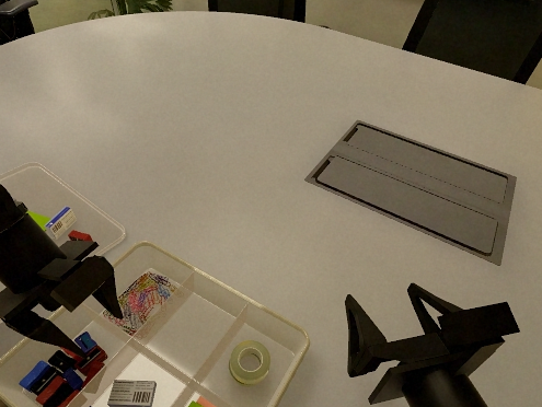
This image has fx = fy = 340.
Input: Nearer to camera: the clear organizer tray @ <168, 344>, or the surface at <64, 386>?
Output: The surface at <64, 386>
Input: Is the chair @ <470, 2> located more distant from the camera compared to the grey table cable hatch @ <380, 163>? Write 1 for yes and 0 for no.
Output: 1
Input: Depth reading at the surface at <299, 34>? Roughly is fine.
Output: 1.38 meters
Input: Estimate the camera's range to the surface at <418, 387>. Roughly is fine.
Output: 0.27 meters
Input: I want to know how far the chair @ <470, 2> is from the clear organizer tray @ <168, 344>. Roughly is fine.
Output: 1.50 meters
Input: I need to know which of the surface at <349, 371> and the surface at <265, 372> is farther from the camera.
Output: The surface at <265, 372>
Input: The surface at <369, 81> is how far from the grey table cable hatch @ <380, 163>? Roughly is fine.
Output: 0.44 meters
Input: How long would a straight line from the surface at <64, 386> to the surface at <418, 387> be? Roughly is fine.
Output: 0.39 meters
